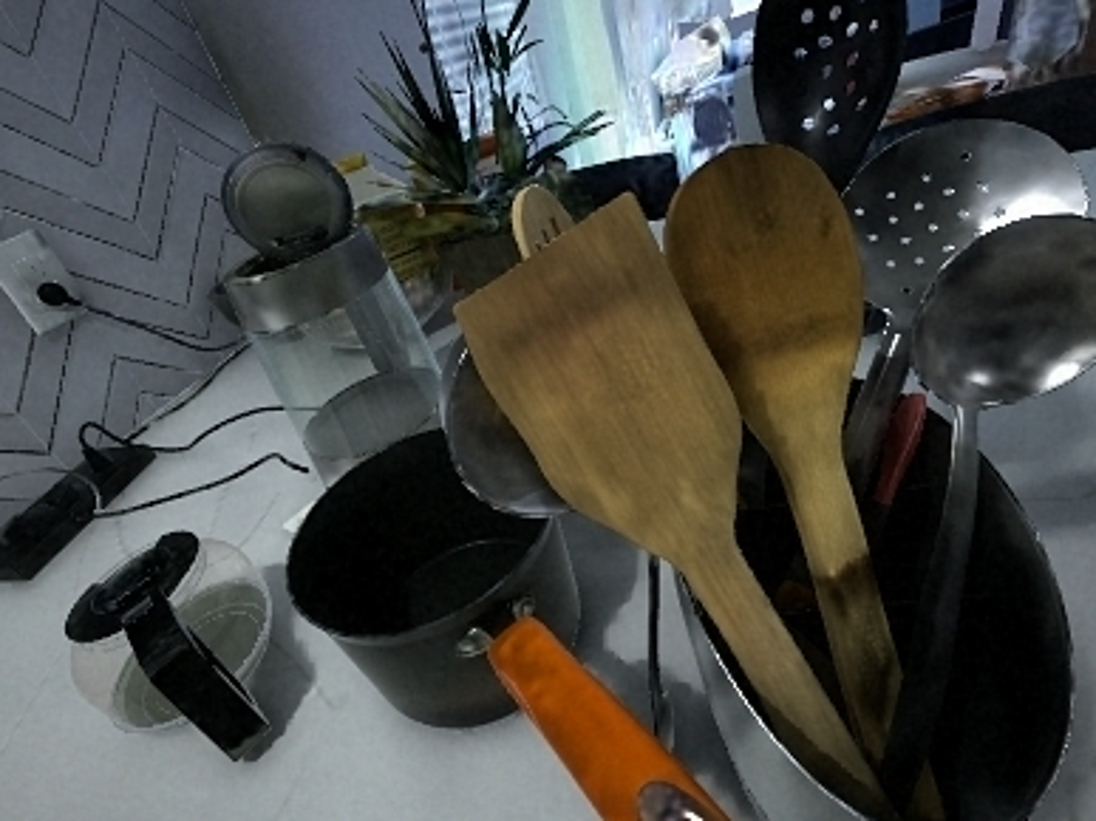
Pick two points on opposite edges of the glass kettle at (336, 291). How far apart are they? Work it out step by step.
Actual size ≈ 12.6 cm
Edge pixels: (249, 337), (387, 266)
Size in the image = sqrt((387 - 249)^2 + (337 - 266)^2) = 155 px
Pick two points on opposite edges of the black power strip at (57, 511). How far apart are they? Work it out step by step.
Actual size ≈ 6.3 cm
Edge pixels: (41, 495), (79, 533)
Size in the image = sqrt((79 - 41)^2 + (533 - 495)^2) = 54 px
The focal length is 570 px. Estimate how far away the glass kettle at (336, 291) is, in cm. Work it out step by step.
Distance = focal length * actual size / size in the image = 570 * 12.6 / 155 = 46.3 cm
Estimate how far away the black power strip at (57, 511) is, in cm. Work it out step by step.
Distance = focal length * actual size / size in the image = 570 * 6.3 / 54 = 66.5 cm
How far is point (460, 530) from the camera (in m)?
0.457
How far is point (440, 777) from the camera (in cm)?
32.4
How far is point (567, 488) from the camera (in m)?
0.168
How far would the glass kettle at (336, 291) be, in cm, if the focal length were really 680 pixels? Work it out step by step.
Distance = focal length * actual size / size in the image = 680 * 12.6 / 155 = 55.3 cm
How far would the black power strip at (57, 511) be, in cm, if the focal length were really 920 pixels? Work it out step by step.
Distance = focal length * actual size / size in the image = 920 * 6.3 / 54 = 107.3 cm
